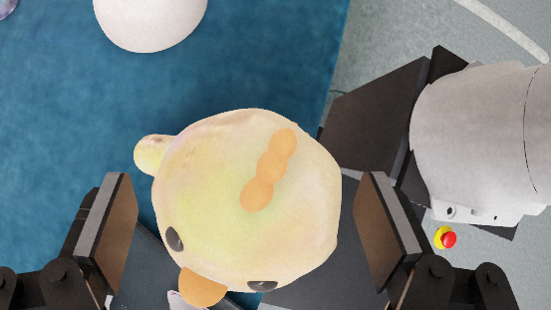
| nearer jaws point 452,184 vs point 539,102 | Point 539,102. |
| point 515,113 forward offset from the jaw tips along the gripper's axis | 60 millimeters. |
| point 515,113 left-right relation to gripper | Right. |
